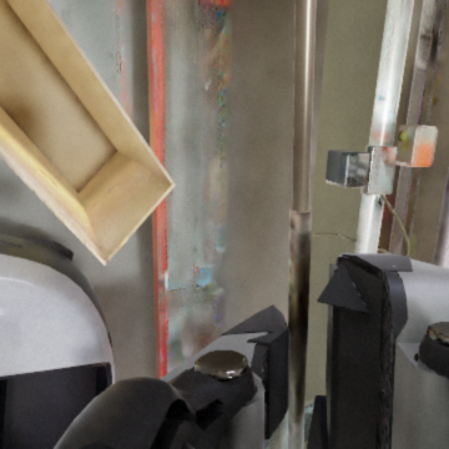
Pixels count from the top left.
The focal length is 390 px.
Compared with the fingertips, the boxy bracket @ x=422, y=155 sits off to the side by 4.2 inches right.
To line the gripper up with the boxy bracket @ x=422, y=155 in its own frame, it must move 2.6 inches up.
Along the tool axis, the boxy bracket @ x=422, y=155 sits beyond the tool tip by 7.5 inches.
